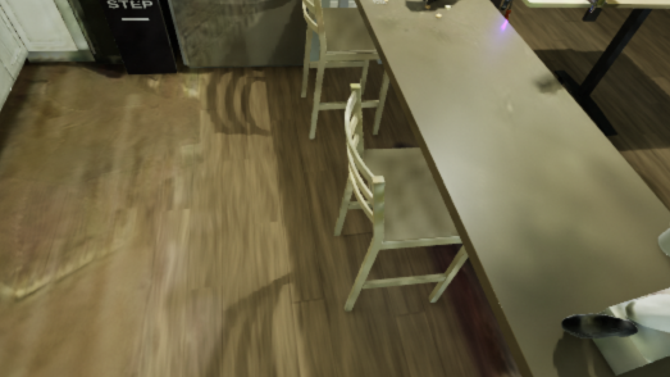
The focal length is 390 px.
Estimate depth: the wooden chair at 391,194. [feet] Number only.
Answer:
4.7
Estimate depth: the black curved slab at 609,323. [feet] Number only.
Answer:
2.4
Estimate depth: the folded step stool at 133,10. [feet] Number only.
Answer:
7.7
